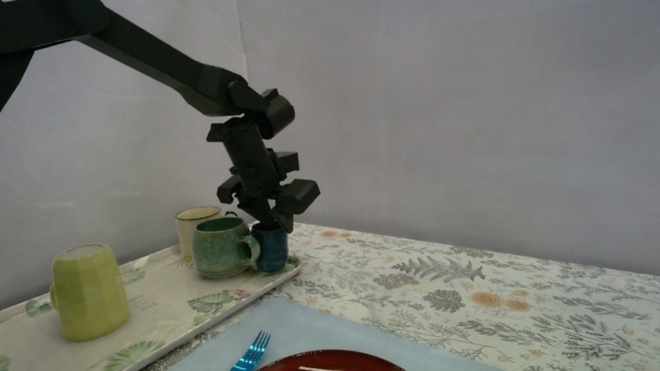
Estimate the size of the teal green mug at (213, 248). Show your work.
True size ≈ 11.9 cm
Opposite edges: (191, 254), (255, 238)
Size in the image = sqrt((255 - 191)^2 + (254 - 238)^2) = 66 px
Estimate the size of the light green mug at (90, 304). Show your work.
True size ≈ 13.1 cm
Opposite edges: (73, 247), (101, 337)
Size in the image = sqrt((101 - 73)^2 + (337 - 247)^2) = 94 px
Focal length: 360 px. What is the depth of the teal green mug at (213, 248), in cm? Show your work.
Distance = focal length * true size / size in the image = 360 * 11.9 / 66 = 64.9 cm
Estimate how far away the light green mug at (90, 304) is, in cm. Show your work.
Distance = focal length * true size / size in the image = 360 * 13.1 / 94 = 50.2 cm
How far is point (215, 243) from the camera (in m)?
0.617
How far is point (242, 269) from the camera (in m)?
0.647
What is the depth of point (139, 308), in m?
0.559
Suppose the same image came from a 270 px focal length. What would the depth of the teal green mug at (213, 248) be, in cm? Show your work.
Distance = focal length * true size / size in the image = 270 * 11.9 / 66 = 48.7 cm
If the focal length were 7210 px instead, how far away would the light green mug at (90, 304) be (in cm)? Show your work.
Distance = focal length * true size / size in the image = 7210 * 13.1 / 94 = 1004.8 cm
